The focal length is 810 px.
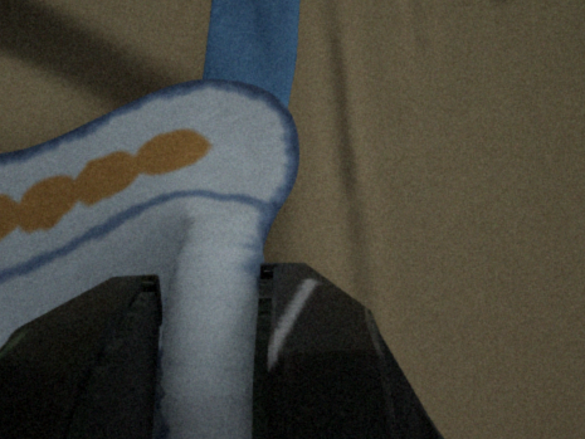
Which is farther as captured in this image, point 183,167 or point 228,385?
point 183,167

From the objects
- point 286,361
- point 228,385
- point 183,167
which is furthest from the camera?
point 183,167

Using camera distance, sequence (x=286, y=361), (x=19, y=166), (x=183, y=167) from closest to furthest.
(x=286, y=361)
(x=183, y=167)
(x=19, y=166)

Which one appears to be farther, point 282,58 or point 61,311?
point 282,58

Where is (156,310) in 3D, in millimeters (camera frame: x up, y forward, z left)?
(-9, 80, 13)

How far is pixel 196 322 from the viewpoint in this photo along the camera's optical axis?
7.5 cm

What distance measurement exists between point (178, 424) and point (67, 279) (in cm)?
4.4

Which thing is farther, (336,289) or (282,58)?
(282,58)

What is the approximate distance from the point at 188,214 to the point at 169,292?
0.017 meters

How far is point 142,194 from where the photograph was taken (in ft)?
0.356

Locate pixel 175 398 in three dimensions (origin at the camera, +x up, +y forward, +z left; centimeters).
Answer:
(-1.6, 7.5, 1.1)

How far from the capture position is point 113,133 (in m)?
0.122

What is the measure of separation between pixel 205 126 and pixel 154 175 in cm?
1.1

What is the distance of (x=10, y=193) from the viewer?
12.8cm

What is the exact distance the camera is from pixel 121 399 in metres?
0.061

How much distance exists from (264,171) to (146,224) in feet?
0.054

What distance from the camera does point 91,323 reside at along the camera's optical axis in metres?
0.064

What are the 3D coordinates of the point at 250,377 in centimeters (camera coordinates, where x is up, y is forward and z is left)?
(-1.5, 7.6, 0.4)

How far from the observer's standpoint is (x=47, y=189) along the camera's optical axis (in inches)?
4.87

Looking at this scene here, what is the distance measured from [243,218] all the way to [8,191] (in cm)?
5.7

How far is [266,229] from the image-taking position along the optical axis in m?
0.094

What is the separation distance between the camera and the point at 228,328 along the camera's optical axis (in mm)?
75
